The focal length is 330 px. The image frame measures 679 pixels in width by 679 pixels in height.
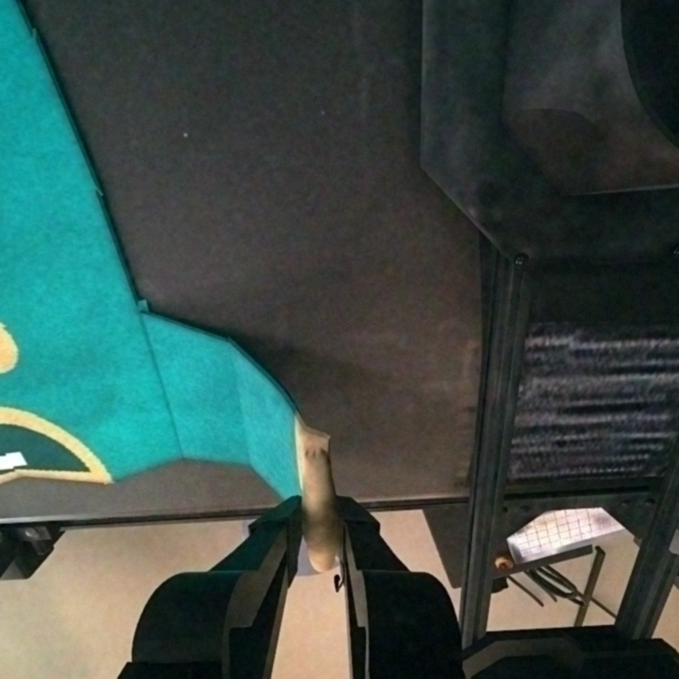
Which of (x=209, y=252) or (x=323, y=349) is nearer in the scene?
(x=209, y=252)

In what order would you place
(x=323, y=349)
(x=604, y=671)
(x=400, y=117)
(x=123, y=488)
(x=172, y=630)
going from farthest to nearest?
(x=604, y=671) > (x=123, y=488) > (x=323, y=349) > (x=400, y=117) > (x=172, y=630)

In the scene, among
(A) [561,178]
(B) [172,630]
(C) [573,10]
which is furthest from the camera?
(A) [561,178]

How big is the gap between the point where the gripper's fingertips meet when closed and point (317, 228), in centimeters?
16.0

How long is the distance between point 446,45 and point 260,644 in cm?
25.2

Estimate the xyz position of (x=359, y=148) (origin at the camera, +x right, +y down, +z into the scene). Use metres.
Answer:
(0.012, -0.113, 0.195)

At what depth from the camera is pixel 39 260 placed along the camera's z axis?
21.0 centimetres

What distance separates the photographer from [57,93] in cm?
18.0

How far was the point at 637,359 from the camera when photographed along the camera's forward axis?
0.245 m

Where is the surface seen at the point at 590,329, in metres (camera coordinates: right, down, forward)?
(0.180, -0.007, 0.236)

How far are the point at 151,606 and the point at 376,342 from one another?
0.187 metres

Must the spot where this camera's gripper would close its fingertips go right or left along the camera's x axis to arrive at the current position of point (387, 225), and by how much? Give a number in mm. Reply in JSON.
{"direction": "right", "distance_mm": 39}

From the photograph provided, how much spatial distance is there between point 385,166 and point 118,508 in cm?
34.6

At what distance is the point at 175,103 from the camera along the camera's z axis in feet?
0.613

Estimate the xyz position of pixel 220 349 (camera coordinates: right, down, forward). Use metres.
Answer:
(-0.075, 0.006, 0.206)

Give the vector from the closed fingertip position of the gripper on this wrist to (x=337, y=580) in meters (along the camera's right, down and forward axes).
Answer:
(0.007, 0.010, -0.029)

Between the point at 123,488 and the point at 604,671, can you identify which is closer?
the point at 123,488

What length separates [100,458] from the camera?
0.262 meters

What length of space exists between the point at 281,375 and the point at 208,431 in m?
0.066

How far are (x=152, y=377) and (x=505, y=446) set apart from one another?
10.46 inches

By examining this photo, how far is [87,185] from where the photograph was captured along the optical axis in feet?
0.642

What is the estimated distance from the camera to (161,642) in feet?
0.224

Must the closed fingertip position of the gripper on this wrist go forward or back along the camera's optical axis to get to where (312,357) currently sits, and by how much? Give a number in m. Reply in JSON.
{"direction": "forward", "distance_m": 0.094}

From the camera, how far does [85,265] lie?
0.211 m

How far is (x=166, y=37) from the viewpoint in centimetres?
17.7

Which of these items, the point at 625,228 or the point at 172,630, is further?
the point at 625,228
